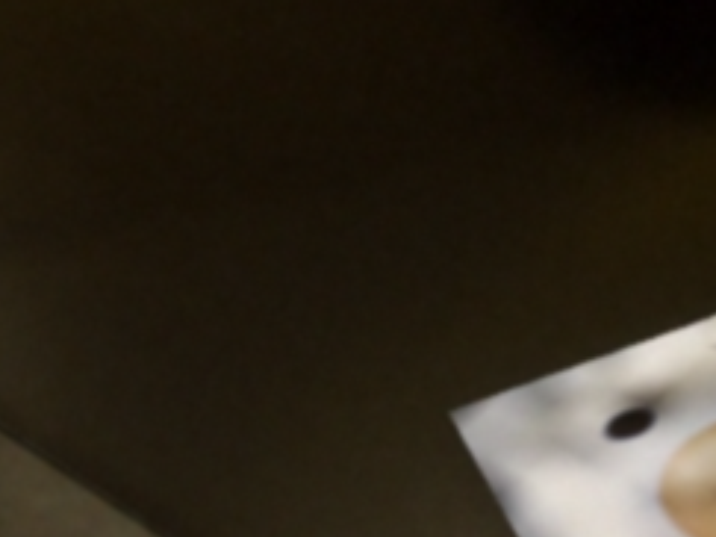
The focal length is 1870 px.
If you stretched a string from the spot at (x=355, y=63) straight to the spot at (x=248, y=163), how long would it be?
about 40 mm
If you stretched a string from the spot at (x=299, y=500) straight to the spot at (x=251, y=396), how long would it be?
about 31 mm
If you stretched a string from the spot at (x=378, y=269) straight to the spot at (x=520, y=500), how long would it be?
about 76 mm
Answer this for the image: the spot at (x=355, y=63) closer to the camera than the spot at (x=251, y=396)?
nope
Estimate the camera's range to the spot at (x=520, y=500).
about 314 mm
